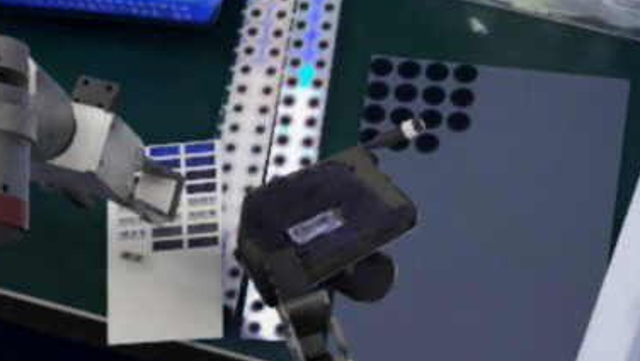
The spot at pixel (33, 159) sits 1.6 m from the camera.
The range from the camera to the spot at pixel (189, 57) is 1.9 m.
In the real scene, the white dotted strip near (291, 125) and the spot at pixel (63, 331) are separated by 0.2 m, point to point.
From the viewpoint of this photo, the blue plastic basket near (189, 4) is 1.9 m away.
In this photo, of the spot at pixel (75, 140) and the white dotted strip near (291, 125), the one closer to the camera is the spot at pixel (75, 140).
